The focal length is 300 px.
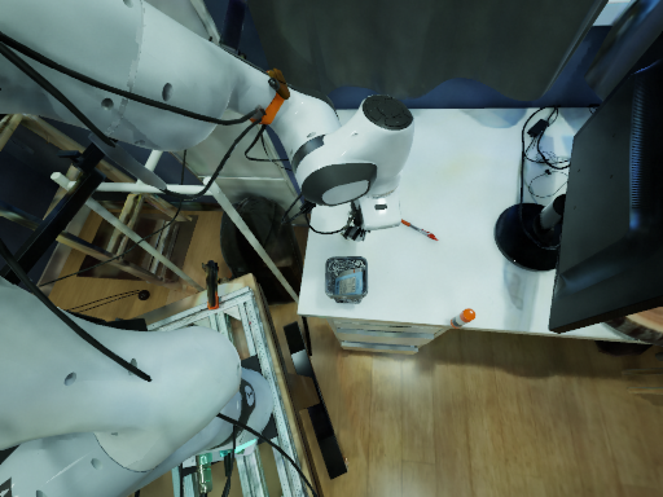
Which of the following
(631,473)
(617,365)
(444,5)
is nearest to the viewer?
(444,5)

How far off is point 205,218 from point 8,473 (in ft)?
5.477

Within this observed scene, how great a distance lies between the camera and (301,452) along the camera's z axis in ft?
2.027

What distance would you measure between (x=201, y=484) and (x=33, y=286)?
0.501 metres

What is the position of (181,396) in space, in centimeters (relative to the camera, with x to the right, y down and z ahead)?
(-14.6, 14.4, 28.9)

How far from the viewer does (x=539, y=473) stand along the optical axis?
1.178 m

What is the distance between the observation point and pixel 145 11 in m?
0.216

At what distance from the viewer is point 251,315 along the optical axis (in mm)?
710

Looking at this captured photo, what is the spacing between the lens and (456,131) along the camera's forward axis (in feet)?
3.252

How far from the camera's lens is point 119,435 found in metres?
0.269

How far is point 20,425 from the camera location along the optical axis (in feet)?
0.699

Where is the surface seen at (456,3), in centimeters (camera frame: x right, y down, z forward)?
(29.7, -58.3, 70.5)

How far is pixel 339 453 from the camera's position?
1144 millimetres

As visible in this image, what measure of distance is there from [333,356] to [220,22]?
1342 mm

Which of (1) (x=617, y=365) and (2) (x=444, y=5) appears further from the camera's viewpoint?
(1) (x=617, y=365)

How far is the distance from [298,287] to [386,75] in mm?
1009

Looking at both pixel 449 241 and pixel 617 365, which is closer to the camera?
pixel 449 241
